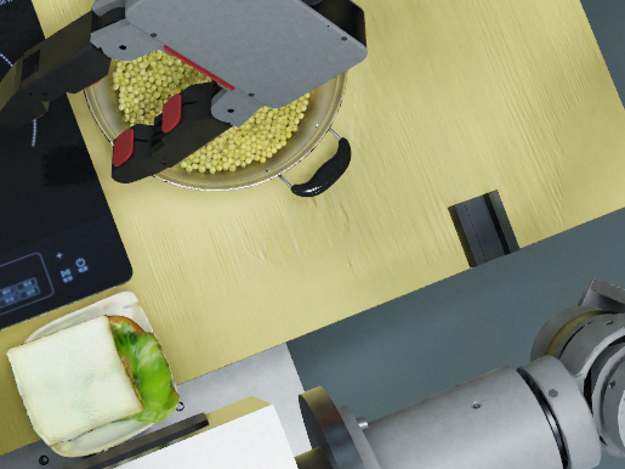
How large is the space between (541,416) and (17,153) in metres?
0.660

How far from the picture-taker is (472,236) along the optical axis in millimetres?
1283

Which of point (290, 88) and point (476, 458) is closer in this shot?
point (476, 458)

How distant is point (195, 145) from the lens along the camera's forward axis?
1064 mm

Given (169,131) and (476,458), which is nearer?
(476,458)

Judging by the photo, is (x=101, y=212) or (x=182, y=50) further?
(x=101, y=212)

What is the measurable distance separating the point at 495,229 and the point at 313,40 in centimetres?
44.0

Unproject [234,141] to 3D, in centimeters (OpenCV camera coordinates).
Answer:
(-8.5, -10.1, 127.3)

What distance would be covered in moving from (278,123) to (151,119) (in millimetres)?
138

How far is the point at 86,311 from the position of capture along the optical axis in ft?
4.039

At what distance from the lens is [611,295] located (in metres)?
0.863

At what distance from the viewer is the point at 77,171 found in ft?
3.963

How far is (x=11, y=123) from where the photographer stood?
102.9 cm

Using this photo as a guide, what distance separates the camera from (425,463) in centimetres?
76.1

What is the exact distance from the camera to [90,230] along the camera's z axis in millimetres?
1203

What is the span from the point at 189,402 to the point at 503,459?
84.8 cm

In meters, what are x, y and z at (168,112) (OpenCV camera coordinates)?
(-0.131, -0.111, 1.058)

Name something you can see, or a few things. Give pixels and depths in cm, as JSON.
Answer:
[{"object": "bread slice", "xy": [52, 373], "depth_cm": 119.7}, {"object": "steel pot", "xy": [323, 179], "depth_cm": 120.8}, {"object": "lettuce leaf", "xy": [157, 385], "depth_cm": 120.4}]
